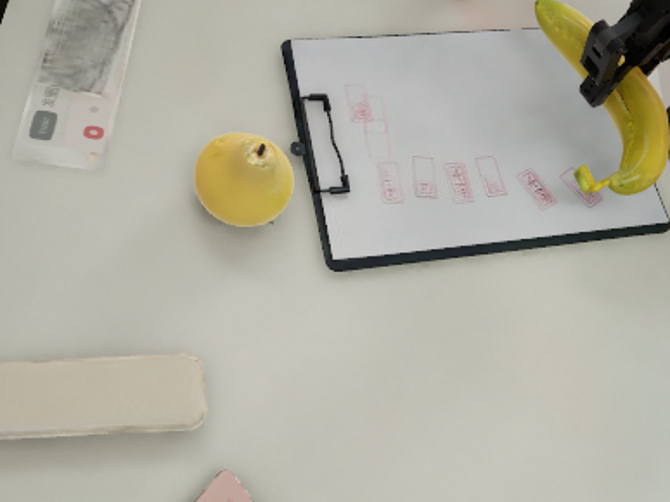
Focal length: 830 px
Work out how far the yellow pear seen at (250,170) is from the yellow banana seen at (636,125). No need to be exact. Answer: 30 cm
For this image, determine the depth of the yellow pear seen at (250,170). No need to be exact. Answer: 58 cm
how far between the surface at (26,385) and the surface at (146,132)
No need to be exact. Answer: 23 cm
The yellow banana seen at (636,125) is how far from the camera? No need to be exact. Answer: 64 cm
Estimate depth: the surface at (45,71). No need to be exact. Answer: 68 cm
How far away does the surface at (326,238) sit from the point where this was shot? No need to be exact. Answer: 66 cm
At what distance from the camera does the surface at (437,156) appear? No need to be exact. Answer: 71 cm
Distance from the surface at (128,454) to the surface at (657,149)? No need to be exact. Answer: 44 cm
